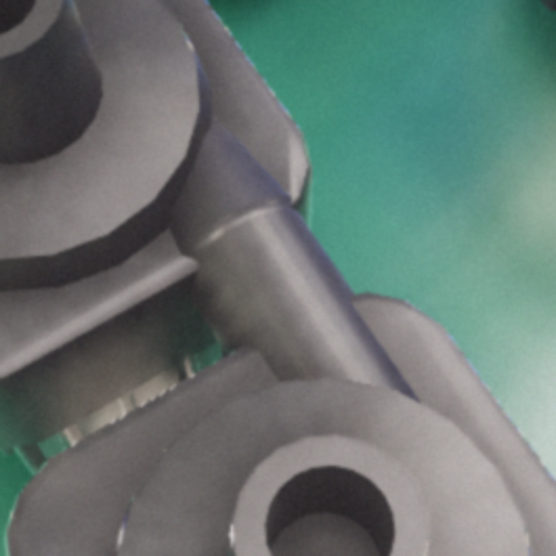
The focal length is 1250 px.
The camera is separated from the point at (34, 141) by 100 mm.
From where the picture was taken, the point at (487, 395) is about 99 mm away.
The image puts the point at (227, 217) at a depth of 102 mm.
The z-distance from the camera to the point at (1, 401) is 103 mm.
